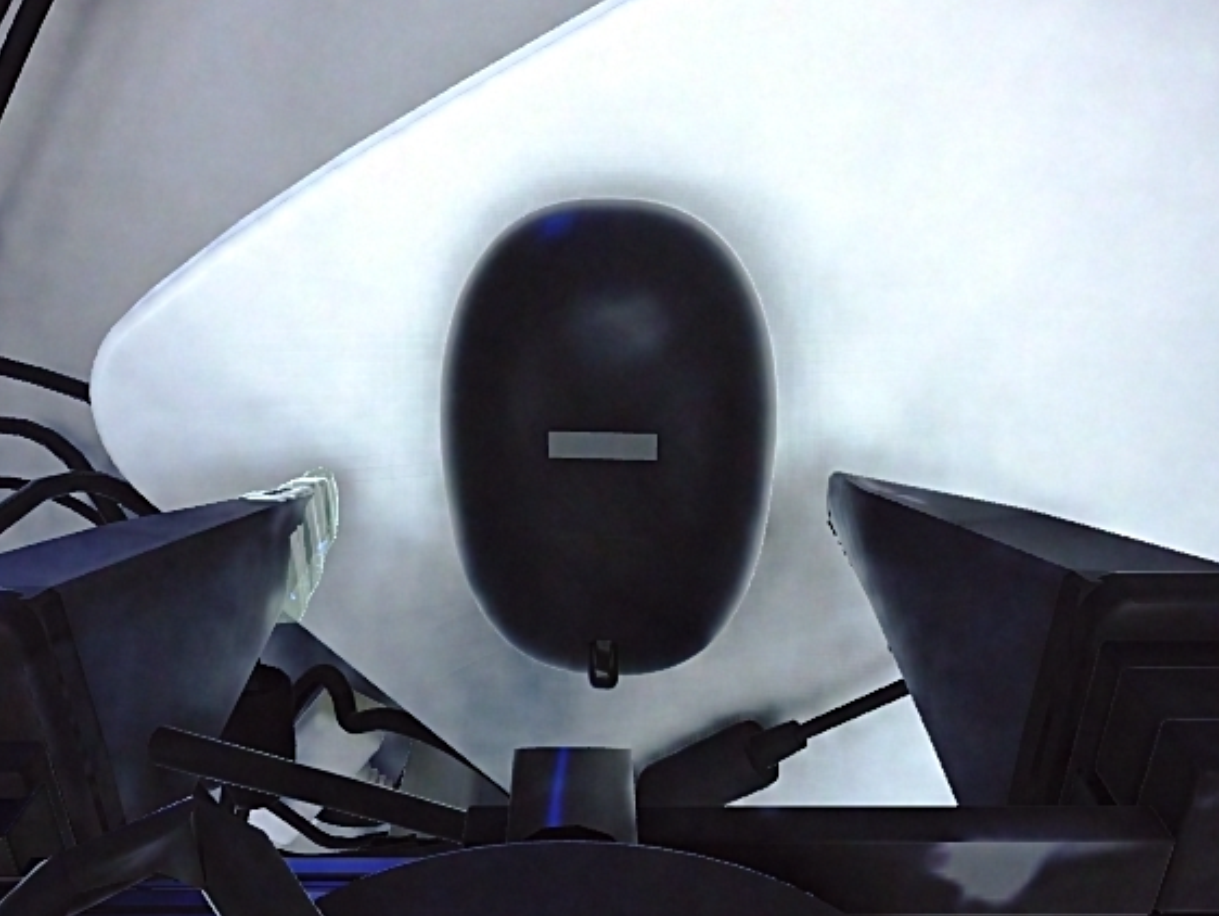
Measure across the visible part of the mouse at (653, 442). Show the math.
Physical size ~ 5.8 cm
Endpoints: (440, 442), (775, 442)
Size in the image = 775 - 440 = 335 px
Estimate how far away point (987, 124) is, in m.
0.154
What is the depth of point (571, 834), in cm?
6.7
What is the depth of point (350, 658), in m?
0.229
